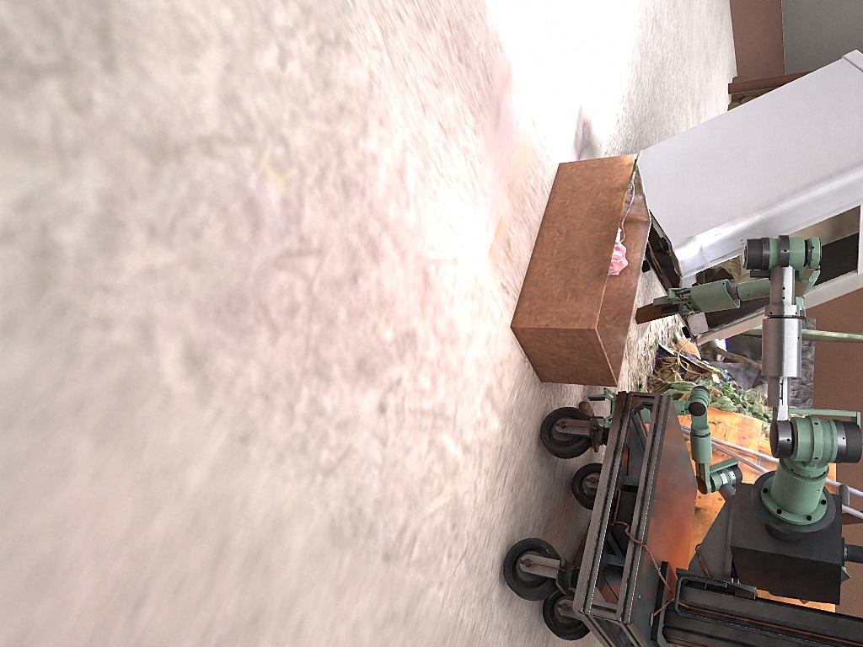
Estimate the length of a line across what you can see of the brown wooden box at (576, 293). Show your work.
Real size ≈ 66.6 cm
Endpoints: (558, 383), (604, 157)
Size in the image = √((604 − 558)² + (383 − 157)²) = 231 px
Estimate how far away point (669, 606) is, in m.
1.638
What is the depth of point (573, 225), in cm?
186.0
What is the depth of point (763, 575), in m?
1.654
